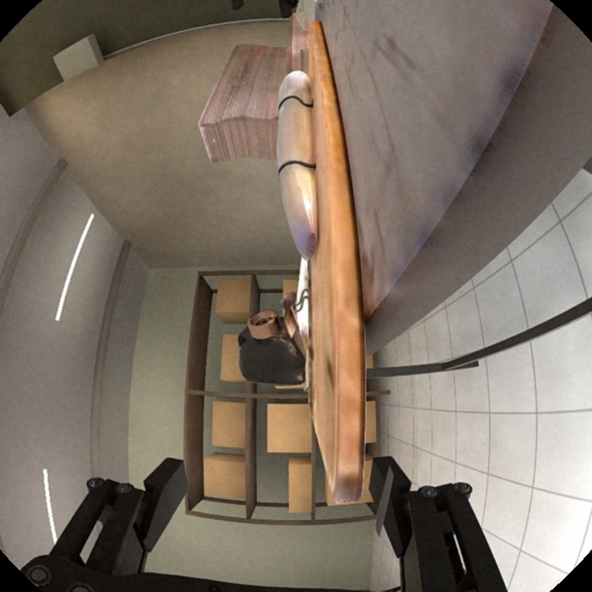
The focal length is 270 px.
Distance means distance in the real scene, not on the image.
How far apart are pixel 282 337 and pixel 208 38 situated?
161.0 centimetres

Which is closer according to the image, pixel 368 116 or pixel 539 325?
pixel 368 116

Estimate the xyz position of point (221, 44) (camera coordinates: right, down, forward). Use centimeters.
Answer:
(-41.3, -139.7, 98.4)

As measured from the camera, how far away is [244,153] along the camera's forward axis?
57.9 cm

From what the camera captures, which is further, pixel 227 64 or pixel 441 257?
pixel 227 64

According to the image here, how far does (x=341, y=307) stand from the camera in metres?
0.13

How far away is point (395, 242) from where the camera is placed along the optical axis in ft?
0.28

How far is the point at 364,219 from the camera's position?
0.417 ft

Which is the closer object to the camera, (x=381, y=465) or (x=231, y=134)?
(x=381, y=465)

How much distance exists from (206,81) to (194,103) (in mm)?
191

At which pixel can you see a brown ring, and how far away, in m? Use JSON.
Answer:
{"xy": [266, 321], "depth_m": 0.827}

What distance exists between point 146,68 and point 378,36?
1.85 metres

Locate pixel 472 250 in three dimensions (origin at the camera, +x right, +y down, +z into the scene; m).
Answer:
(0.052, -0.013, 0.066)

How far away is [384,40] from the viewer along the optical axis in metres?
0.07

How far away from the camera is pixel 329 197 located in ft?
0.51

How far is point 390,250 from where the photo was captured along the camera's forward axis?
92 millimetres

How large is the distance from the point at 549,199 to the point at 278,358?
0.94 meters

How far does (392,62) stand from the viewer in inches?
2.52
